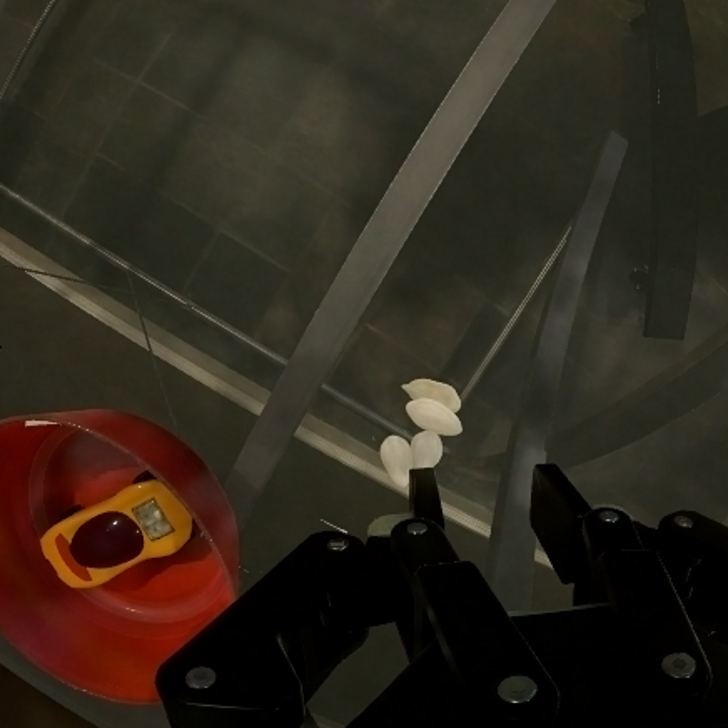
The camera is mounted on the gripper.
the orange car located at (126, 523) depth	7 inches
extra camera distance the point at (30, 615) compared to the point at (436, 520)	2 inches
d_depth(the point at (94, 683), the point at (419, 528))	2 inches
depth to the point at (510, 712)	2 inches
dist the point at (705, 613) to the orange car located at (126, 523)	7 inches
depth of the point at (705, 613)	4 inches
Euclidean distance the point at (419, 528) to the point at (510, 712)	2 inches
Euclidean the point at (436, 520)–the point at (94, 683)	6 inches
